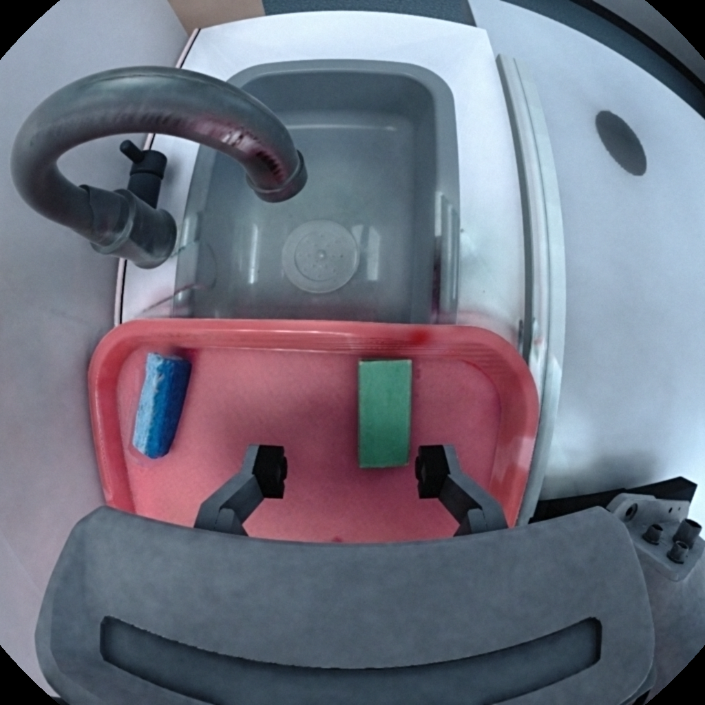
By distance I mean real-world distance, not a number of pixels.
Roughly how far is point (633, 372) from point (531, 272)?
158 millimetres

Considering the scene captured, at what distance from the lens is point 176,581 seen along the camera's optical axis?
64mm

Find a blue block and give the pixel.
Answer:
(164, 422)

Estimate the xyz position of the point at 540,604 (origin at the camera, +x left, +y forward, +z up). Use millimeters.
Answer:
(-52, 57, -70)

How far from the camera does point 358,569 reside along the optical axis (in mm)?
72

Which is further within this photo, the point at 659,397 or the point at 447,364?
the point at 659,397

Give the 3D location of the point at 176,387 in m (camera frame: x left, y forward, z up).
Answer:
(0.106, 0.170, -0.021)

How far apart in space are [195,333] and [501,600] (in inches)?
7.34

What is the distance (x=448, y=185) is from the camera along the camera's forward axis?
0.176 metres

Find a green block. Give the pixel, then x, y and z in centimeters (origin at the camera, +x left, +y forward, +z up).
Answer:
[385, 425], at (-1.8, 17.0, -4.0)

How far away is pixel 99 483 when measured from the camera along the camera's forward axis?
170 mm

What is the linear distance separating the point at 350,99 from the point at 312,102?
0.033 metres

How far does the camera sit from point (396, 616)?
6.1cm

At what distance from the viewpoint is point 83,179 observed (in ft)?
0.432

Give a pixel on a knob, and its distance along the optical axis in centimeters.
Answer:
(144, 160), 14.5 centimeters

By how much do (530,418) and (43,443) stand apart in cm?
30.1

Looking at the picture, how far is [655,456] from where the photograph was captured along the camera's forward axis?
0.212 meters

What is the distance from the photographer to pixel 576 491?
0.701 feet

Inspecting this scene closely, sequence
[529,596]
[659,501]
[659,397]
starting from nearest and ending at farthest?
[529,596] → [659,501] → [659,397]
